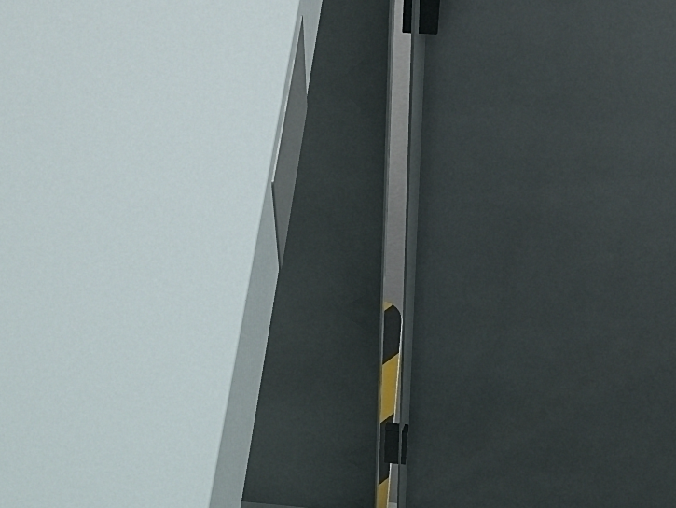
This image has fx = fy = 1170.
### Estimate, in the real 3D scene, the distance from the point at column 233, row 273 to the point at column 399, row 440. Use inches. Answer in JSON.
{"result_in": 28.3}

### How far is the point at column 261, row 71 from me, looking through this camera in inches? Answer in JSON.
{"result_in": 6.1}

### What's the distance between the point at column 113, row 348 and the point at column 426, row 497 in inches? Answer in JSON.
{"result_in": 32.9}

